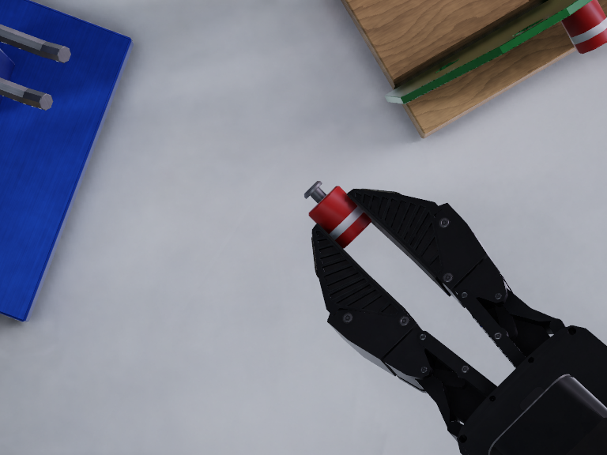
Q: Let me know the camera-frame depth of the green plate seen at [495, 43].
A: Around 1.3 metres.
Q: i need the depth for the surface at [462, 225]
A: Around 1.3 metres.
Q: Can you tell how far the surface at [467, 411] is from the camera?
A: Around 1.3 metres.
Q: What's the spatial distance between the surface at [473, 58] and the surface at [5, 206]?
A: Around 0.3 metres.
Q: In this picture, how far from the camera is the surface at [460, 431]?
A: Around 1.2 metres.
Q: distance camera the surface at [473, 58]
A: Around 1.3 metres.
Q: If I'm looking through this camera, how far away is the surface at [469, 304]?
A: Around 1.3 metres.
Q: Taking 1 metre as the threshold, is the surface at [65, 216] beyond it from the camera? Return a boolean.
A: True
